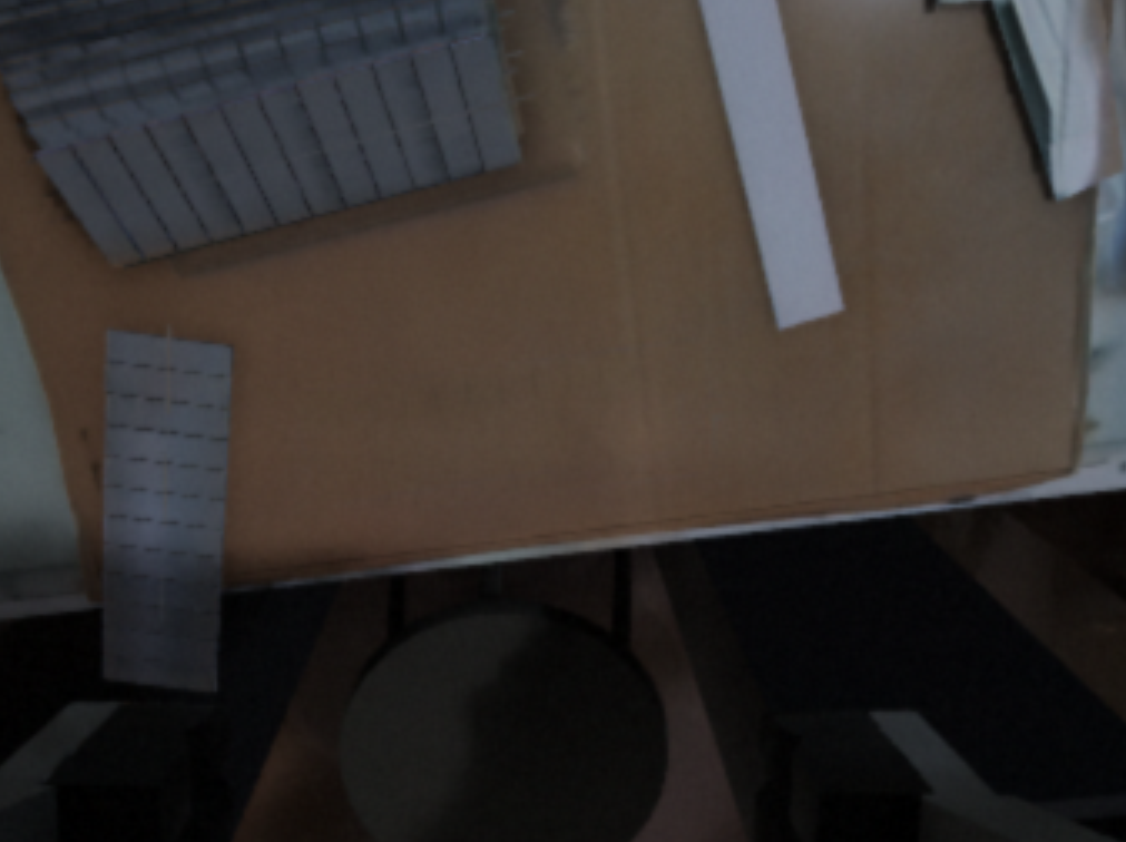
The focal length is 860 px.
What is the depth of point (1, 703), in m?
0.487
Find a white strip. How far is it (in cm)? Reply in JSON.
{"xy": [733, 11], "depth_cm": 24.6}
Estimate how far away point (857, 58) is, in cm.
25.1
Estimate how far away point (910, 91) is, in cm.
25.4
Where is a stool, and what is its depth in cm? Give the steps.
Pixel: (522, 786)
Edge pixels: (338, 746), (664, 708)
Size in pixels = sqrt((664 - 338)^2 + (746 - 708)^2) = 328 px
Actual size: about 27.3 cm
Depth = focal length * actual size / size in pixels = 860 * 27.3 / 328 = 71.6 cm
